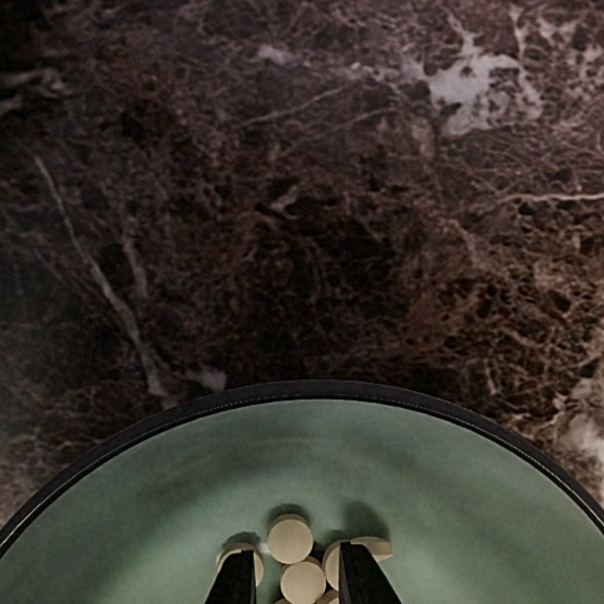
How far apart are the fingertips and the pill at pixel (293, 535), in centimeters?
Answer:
2.6 cm
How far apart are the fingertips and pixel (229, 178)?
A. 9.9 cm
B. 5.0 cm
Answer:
A
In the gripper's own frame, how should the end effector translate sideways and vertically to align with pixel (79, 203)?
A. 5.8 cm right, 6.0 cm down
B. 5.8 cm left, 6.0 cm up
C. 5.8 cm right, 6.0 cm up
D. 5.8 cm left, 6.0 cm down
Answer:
B
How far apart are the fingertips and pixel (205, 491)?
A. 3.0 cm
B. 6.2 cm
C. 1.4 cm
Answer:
A
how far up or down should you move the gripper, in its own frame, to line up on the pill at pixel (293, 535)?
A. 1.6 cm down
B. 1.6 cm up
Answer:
A
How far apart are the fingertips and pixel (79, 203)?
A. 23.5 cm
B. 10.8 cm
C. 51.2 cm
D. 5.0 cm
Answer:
B
